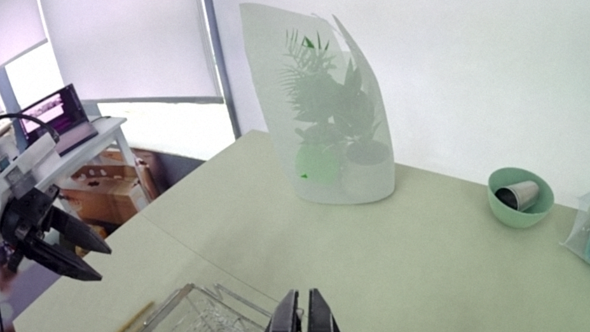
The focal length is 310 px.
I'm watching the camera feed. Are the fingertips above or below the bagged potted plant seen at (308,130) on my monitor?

Below.

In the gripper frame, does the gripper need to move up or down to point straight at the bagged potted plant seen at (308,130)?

Down.

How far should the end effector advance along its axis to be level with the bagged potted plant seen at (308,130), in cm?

33.9 cm.

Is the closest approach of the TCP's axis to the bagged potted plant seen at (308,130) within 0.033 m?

Nope.

